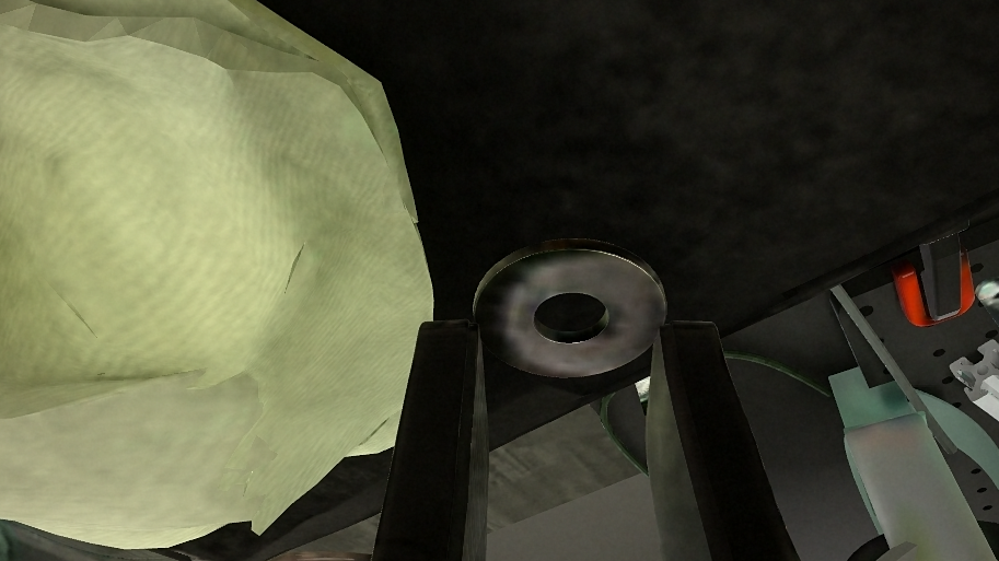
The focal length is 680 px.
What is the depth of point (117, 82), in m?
0.132
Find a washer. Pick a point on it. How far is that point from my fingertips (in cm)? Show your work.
Where the fingertips would meet: pixel (573, 390), depth: about 8.7 cm
Washer: pixel (500, 316), depth: about 7.7 cm
Ahead = object depth - fingertip depth = 7.7 - 8.7 = -1.0 cm
Right of the fingertips: about -0.8 cm
Down from the fingertips: about -1.0 cm
Total distance = sqrt(ahead^2 + right^2 + down^2) = sqrt((-1.0)^2 + (-0.8)^2 + (-1.0)^2) = 1.6 cm
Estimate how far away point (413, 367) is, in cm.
6.9
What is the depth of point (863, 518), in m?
0.482
